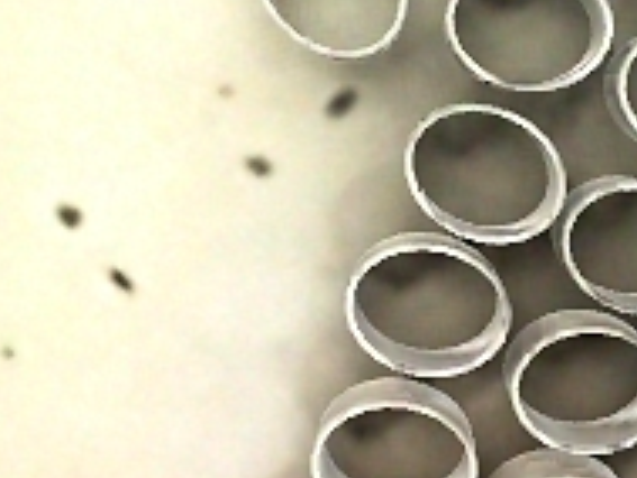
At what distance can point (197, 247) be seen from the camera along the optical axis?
236 mm

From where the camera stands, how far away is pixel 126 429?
0.795 ft

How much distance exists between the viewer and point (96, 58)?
0.232m

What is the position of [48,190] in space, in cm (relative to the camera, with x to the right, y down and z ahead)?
(-5.6, -1.1, 23.7)

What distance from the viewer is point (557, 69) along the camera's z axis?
0.734 feet

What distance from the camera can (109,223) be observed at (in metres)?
0.237

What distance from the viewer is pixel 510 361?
224mm

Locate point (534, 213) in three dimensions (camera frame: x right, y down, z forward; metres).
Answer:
(0.047, -0.005, 0.226)

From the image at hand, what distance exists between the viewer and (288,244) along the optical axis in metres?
0.234

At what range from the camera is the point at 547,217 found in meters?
0.211

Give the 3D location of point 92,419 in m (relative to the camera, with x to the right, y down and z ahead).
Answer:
(-0.047, 0.039, 0.243)

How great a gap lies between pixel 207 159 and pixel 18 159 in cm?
3.9

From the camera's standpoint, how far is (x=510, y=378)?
0.719 ft
